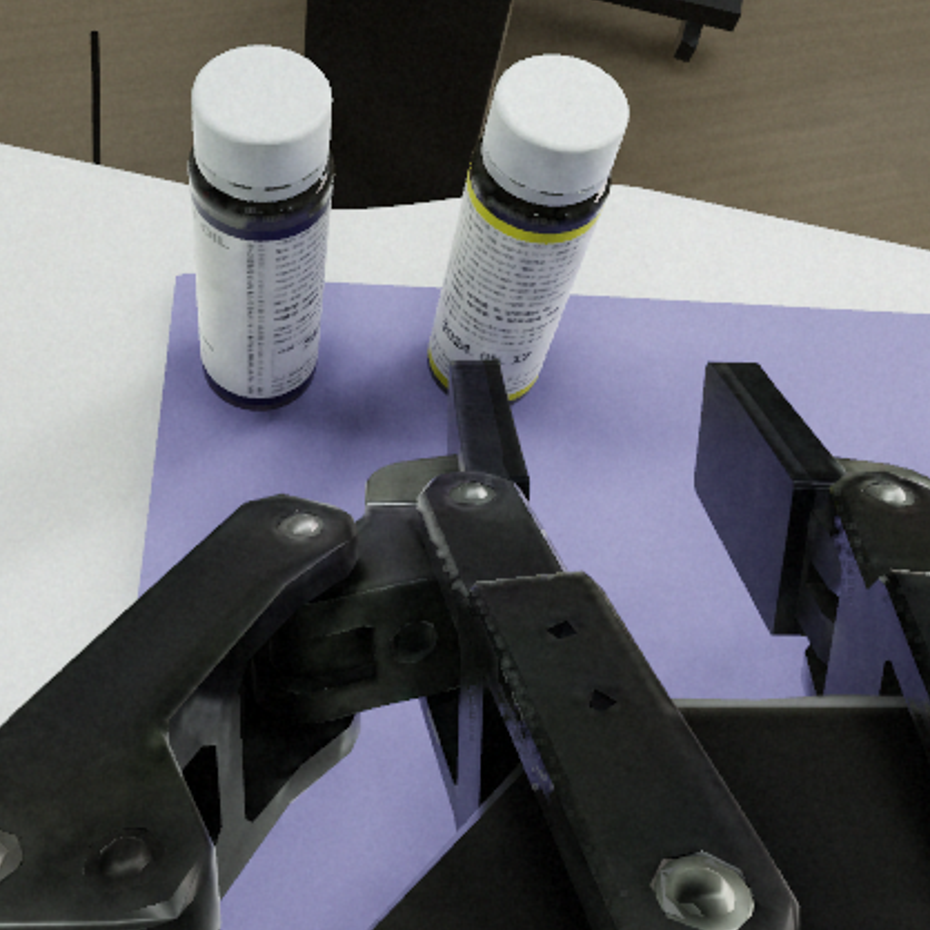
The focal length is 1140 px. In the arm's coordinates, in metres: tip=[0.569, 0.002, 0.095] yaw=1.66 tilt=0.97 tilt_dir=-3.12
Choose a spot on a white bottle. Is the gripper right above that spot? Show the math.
White bottle: pixel (248, 321)
Spot straight below the gripper: (523, 568)
Offset right in the image ≈ -0.054 m
Offset up in the image ≈ 0.031 m
Image right, in the arm's axes = (cos(yaw), sin(yaw)) = (cos(1.66), sin(1.66)) = (-0.089, 0.996)
Image up, in the arm's axes = (-sin(yaw), cos(yaw)) = (-0.996, -0.089)
Move = offset right * image right + offset up * image up = -0.054 * (-0.089, 0.996) + 0.031 * (-0.996, -0.089) = (-0.026, -0.057) m
Goal = tip + move = (0.569, 0.002) + (-0.026, -0.057) = (0.543, -0.055) m
Distance to move = sqrt((-0.026)^2 + (-0.057)^2) = 0.063 m
Lined up (within 0.02 m)? 0.063 >= 0.02, so no
